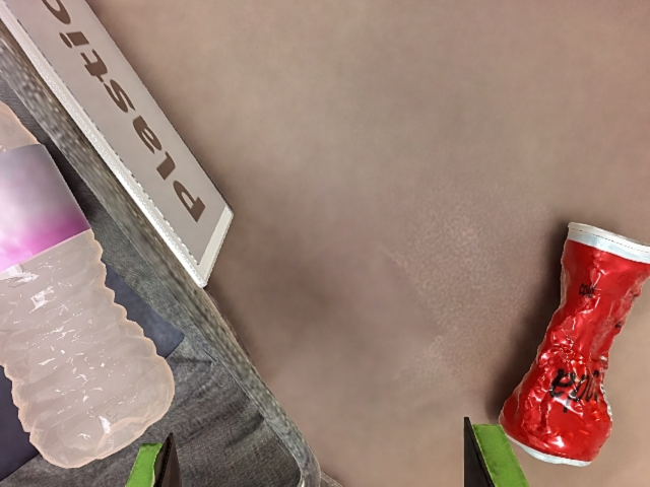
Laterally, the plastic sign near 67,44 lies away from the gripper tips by 8.3 cm to the left.
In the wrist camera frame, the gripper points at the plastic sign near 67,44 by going up.
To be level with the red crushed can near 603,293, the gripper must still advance 16.4 cm.
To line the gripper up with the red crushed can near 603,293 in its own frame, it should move 14.8 cm to the right and 3.1 cm down.
